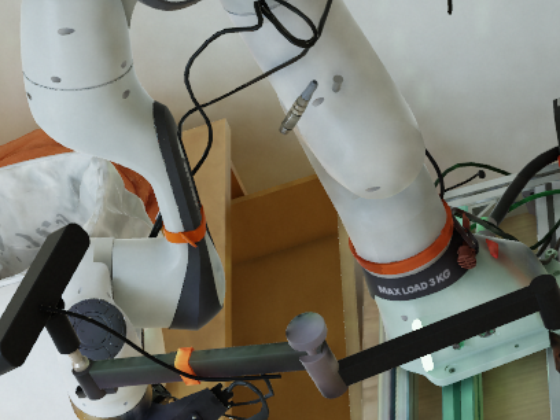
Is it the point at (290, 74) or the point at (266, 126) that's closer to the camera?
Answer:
The point at (290, 74), I think.
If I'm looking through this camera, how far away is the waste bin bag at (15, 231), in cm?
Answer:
258 centimeters or so.
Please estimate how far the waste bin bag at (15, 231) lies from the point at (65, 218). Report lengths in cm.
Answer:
That's roughly 6 centimeters.
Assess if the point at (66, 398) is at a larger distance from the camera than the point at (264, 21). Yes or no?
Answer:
Yes.
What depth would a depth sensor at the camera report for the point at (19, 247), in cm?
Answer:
Roughly 260 centimeters.
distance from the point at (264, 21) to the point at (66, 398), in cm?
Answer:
It's about 61 centimeters.
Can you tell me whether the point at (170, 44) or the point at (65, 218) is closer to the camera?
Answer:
The point at (65, 218) is closest.
